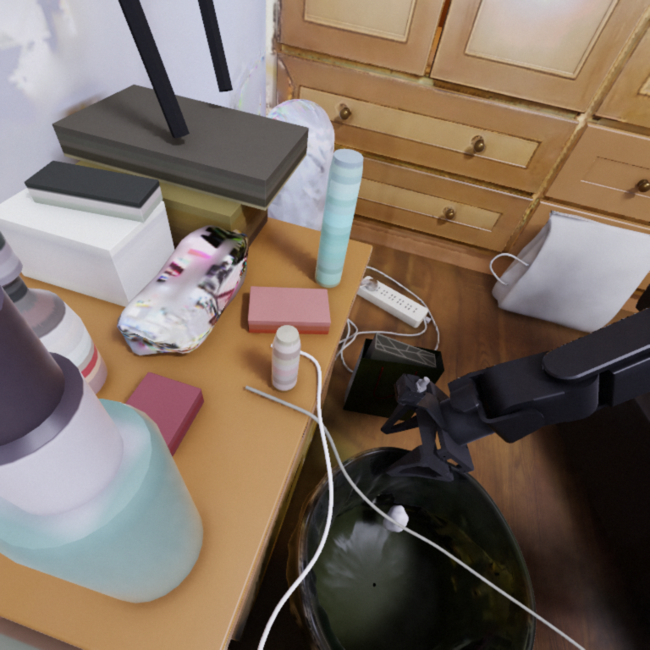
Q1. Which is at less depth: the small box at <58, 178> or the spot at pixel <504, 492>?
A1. That would be the small box at <58, 178>.

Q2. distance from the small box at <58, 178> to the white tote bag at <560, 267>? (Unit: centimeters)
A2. My estimate is 112.1 centimetres.

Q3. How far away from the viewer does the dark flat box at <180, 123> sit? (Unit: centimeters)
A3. It's 39.8 centimetres away.

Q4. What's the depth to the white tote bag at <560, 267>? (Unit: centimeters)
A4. I'd say 103.2 centimetres.

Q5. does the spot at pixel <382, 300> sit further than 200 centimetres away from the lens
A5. no

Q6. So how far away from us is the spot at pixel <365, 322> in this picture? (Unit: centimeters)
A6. The depth is 106.2 centimetres.

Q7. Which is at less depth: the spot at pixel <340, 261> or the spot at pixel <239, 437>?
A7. Should be the spot at pixel <239, 437>.

